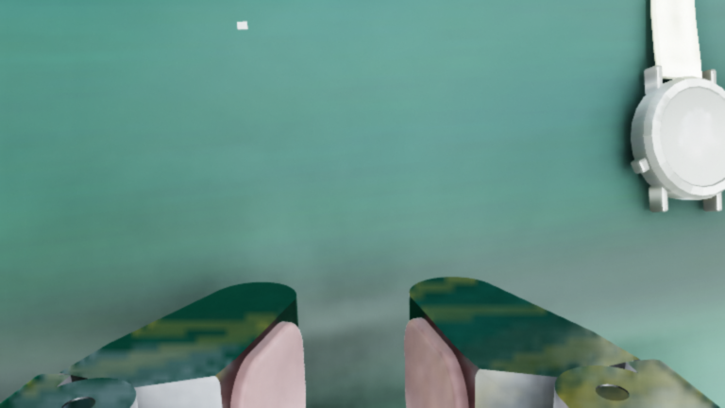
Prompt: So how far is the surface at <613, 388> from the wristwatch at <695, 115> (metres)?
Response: About 0.161 metres.

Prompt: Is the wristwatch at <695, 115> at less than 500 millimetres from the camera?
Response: Yes

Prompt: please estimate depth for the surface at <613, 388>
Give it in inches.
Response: The surface at <613, 388> sits about 4.0 inches away.

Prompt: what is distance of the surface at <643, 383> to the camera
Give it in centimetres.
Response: 10.1 centimetres.

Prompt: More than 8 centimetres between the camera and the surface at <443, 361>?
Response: Yes

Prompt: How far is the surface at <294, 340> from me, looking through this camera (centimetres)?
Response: Estimated at 13.8 centimetres.

